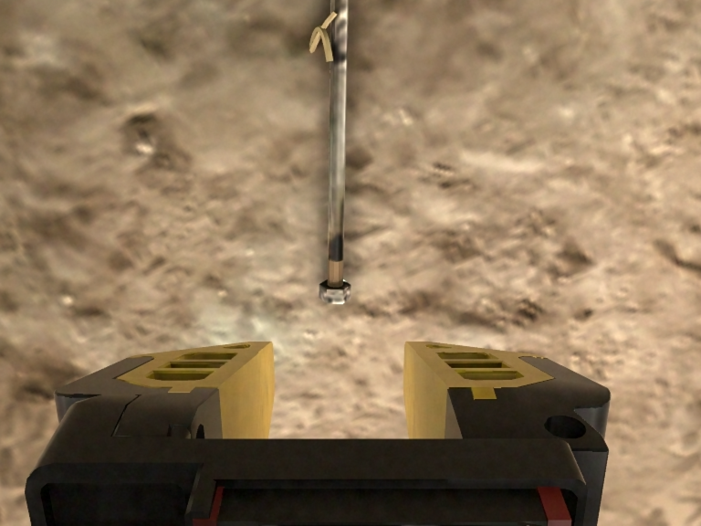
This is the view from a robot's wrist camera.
Taken left-right from the claw, the spot at pixel <336, 212> is located 2 millimetres to the left.
From the end effector fingertips to the spot at pixel <329, 49> it is 99 millimetres.
The horizontal offset in the image from the tool tip to the spot at pixel <327, 22> is 4 millimetres to the left.
To be level with the spot at pixel <327, 22>, the gripper must still advance 78 millimetres.
In the gripper's forward direction, the gap from the tips to the spot at pixel <336, 212> measures 75 millimetres.
In the gripper frame, the vertical correction needed to align with the spot at pixel <336, 212> is 13 millimetres up.
From the wrist cam's viewpoint, getting the tool on the spot at pixel <327, 22> means going up.
